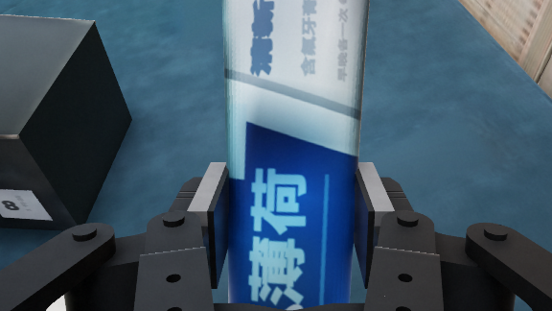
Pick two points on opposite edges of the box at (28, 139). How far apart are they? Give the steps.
Physical size ≈ 14.4 cm
Endpoints: (24, 229), (34, 16)
Size in pixels = √((34 - 24)² + (229 - 16)²) = 213 px
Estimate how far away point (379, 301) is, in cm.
7.6
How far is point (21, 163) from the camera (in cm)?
27.5
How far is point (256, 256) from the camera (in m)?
0.135
